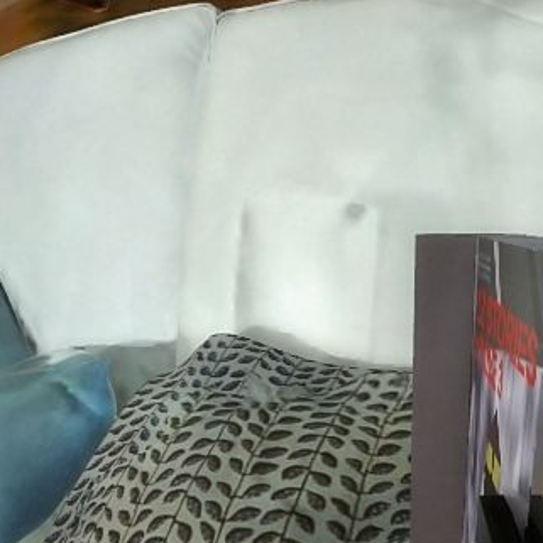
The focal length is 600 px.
| the spot at column 178, row 60 depth (from camera) (mm) | 760 |
| farther item, the spot at column 73, row 474 vs the spot at column 185, row 394 | spot at column 73, row 474 |
| camera range to the spot at column 4, row 423 (mm) | 638 |
| est. distance the spot at column 185, row 394 to the spot at column 90, row 205 (mm) | 400 |
| the spot at column 312, row 537 depth (mm) | 362 |
